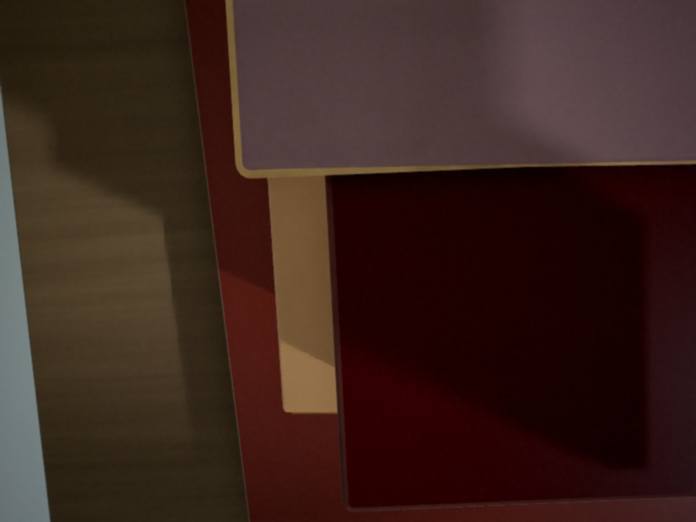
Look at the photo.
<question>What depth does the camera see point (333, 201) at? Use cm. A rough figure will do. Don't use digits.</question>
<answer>Eight centimetres.</answer>
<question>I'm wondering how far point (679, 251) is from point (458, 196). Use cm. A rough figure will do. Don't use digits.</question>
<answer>Three centimetres.</answer>
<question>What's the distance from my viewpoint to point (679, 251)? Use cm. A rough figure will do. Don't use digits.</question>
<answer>Eight centimetres.</answer>
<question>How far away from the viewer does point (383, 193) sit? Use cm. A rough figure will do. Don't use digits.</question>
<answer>Eight centimetres.</answer>
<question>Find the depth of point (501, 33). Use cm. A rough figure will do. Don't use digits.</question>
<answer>Seven centimetres.</answer>
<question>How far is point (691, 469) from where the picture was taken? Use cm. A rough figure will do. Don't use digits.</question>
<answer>Nine centimetres.</answer>
